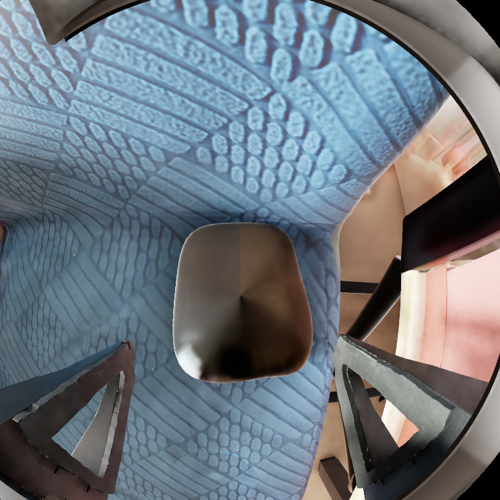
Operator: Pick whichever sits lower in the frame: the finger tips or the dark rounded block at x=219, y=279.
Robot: the finger tips
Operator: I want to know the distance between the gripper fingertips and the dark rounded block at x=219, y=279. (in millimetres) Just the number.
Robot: 42
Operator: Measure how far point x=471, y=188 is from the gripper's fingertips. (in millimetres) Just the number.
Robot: 194
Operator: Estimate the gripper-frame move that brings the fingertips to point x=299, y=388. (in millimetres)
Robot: right: 51; down: 76; forward: 33
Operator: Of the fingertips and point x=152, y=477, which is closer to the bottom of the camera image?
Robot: point x=152, y=477
